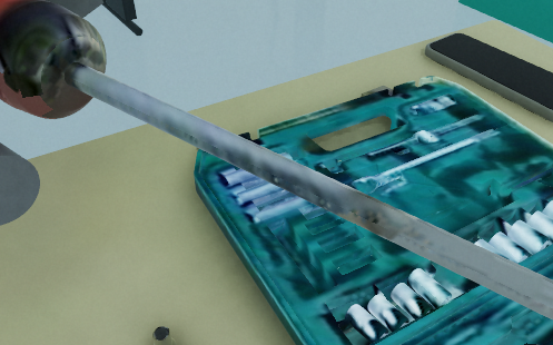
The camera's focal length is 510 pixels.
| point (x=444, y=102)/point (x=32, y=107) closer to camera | point (x=32, y=107) |
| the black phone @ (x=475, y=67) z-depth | 49.6 cm |
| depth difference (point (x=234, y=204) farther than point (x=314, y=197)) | 23.6 cm |
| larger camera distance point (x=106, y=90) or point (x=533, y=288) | point (x=106, y=90) |
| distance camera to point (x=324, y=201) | 9.5 cm |
